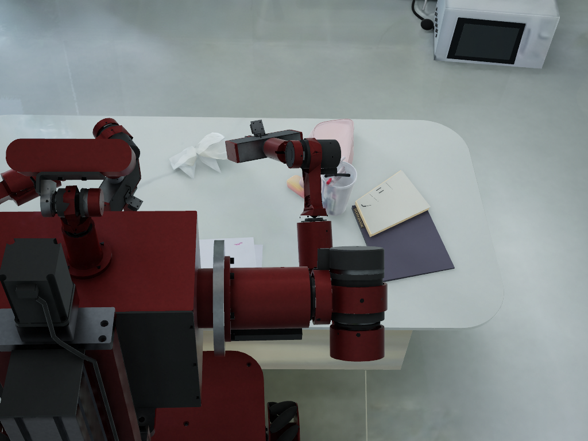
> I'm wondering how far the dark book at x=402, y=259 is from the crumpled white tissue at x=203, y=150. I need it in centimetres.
59.4 centimeters
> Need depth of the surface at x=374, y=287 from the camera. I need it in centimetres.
112.8 centimeters
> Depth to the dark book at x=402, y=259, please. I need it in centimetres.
185.2 centimeters
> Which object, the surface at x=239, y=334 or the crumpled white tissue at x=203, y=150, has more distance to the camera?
the crumpled white tissue at x=203, y=150
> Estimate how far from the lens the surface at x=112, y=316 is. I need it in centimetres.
87.0 centimeters
